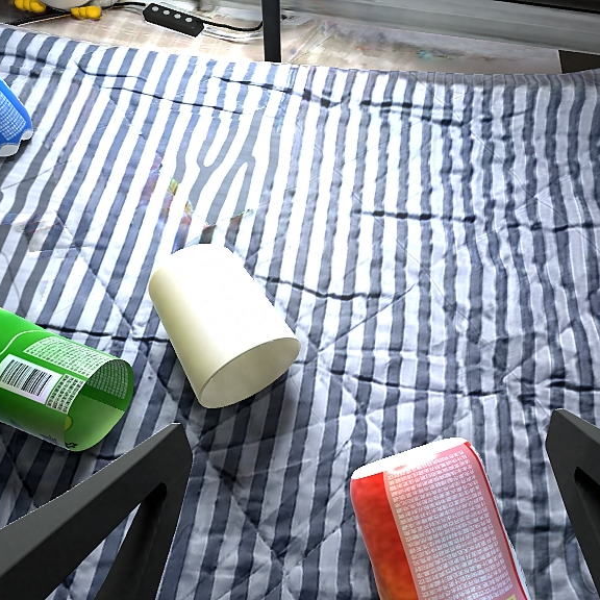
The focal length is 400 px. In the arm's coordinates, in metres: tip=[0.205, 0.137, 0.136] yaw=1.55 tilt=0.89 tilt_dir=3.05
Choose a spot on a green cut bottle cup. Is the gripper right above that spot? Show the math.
Green cut bottle cup: pixel (28, 360)
Spot straight below the gripper: (345, 458)
Gap right in the image: about -0.190 m
Gap up in the image: about 0.058 m
Image right, in the arm's axes = (cos(yaw), sin(yaw)) = (cos(1.55), sin(1.55)) = (0.021, 1.000)
Image up, in the arm's axes = (-sin(yaw), cos(yaw)) = (-1.000, 0.021)
Move = gap right * image right + gap up * image up = -0.190 * (0.021, 1.000) + 0.058 * (-1.000, 0.021) = (-0.062, -0.189) m
Goal = tip + move = (0.205, 0.137) + (-0.062, -0.189) = (0.143, -0.052) m
Length of the move = sqrt((-0.062)^2 + (-0.189)^2) = 0.199 m
Lined up (within 0.02 m)? 0.199 >= 0.02, so no
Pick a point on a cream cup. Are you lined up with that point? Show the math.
Cream cup: pixel (191, 288)
Spot straight below the gripper: (345, 458)
Gap right in the image: about -0.098 m
Gap up in the image: about 0.102 m
Image right, in the arm's axes = (cos(yaw), sin(yaw)) = (cos(1.55), sin(1.55)) = (0.021, 1.000)
Image up, in the arm's axes = (-sin(yaw), cos(yaw)) = (-1.000, 0.021)
Move = gap right * image right + gap up * image up = -0.098 * (0.021, 1.000) + 0.102 * (-1.000, 0.021) = (-0.104, -0.096) m
Goal = tip + move = (0.205, 0.137) + (-0.104, -0.096) = (0.101, 0.041) m
Length of the move = sqrt((-0.104)^2 + (-0.096)^2) = 0.142 m
Lined up (within 0.02 m)? 0.142 >= 0.02, so no
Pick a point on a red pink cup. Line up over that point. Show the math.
Red pink cup: pixel (418, 550)
Spot straight below the gripper: (345, 458)
Gap right in the image: about 0.033 m
Gap up in the image: about -0.045 m
Image right, in the arm's axes = (cos(yaw), sin(yaw)) = (cos(1.55), sin(1.55)) = (0.021, 1.000)
Image up, in the arm's axes = (-sin(yaw), cos(yaw)) = (-1.000, 0.021)
Move = gap right * image right + gap up * image up = 0.033 * (0.021, 1.000) + (-0.045) * (-1.000, 0.021) = (0.046, 0.032) m
Goal = tip + move = (0.205, 0.137) + (0.046, 0.032) = (0.251, 0.169) m
Length of the move = sqrt(0.046^2 + 0.032^2) = 0.056 m
Already lined up (within 0.02 m)? 0.056 >= 0.02, so no
